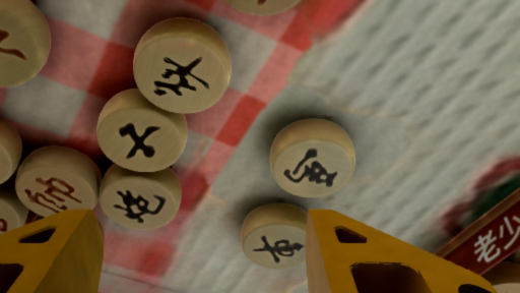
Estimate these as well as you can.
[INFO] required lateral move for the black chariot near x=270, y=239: right
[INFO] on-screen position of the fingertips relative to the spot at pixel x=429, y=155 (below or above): below
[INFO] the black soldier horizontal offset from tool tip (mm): 10 left
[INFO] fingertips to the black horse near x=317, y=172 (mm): 66
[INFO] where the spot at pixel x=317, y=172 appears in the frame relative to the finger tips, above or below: above
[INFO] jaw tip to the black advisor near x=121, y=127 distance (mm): 59
